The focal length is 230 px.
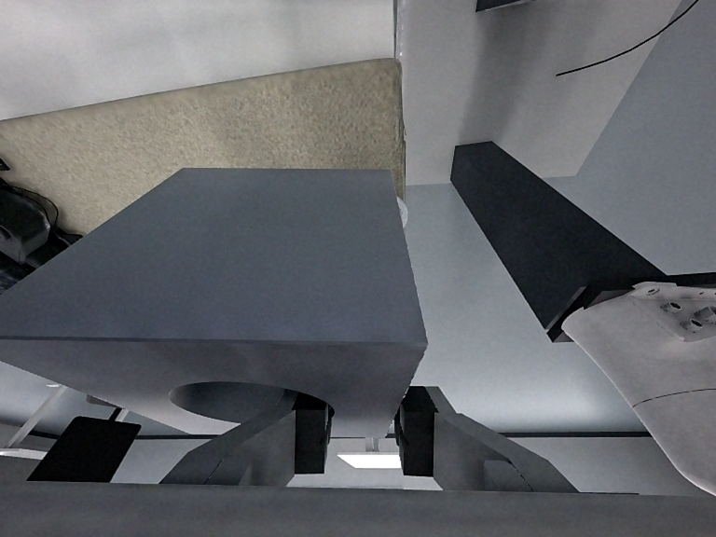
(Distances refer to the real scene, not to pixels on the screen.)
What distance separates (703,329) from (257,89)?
0.627 m

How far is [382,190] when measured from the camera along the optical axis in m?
0.083

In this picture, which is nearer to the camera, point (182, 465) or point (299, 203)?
point (182, 465)

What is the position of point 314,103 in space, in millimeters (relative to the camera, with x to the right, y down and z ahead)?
(-34, -129, 178)

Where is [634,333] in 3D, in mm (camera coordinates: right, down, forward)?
(415, 97, 342)

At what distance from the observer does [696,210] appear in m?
1.113

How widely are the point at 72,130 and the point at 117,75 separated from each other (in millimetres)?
61

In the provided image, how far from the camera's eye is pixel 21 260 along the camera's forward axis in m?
0.242

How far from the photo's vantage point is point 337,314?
0.148 ft

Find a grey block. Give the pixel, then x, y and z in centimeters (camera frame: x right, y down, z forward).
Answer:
(267, 310), at (-1.8, 0.9, 4.6)

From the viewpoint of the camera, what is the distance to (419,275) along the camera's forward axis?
57.81 inches

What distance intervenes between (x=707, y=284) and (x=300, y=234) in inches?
24.18

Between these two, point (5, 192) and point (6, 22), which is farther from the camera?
point (5, 192)

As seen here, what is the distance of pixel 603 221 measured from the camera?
1165 millimetres

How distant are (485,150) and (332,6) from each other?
0.867 m

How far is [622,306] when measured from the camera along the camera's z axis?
36.1cm

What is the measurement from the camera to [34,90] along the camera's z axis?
20.8 centimetres

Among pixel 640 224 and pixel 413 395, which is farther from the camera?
pixel 640 224
